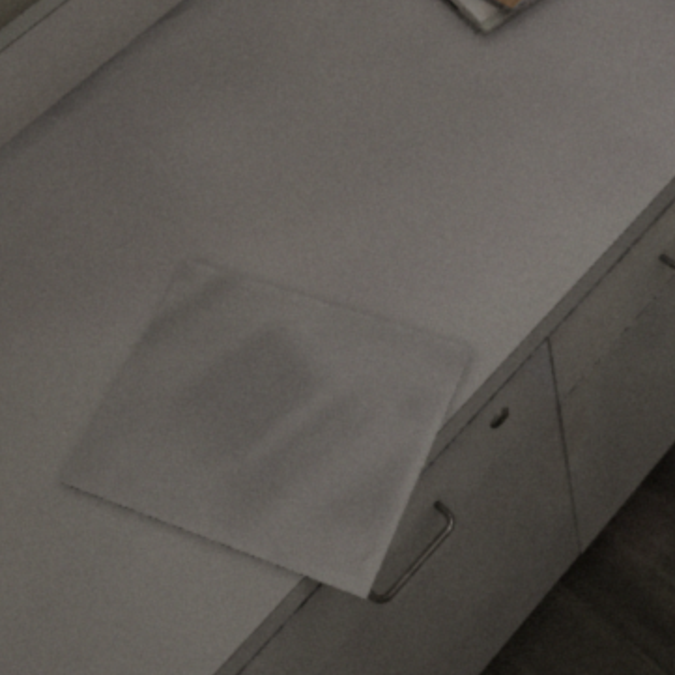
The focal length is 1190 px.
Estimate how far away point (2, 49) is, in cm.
119.1
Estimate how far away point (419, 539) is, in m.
1.158
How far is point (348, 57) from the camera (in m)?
1.274
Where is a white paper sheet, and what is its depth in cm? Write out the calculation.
Pixel: (268, 444)
Endpoints: (217, 542), (310, 299)
Span in the image = sqrt((310 - 217)^2 + (542 - 299)^2) = 260 px
Actual span ≈ 23.4 cm
Distance from the camera = focal length * actual span / span in the image = 1190 * 23.4 / 260 = 107.1 cm
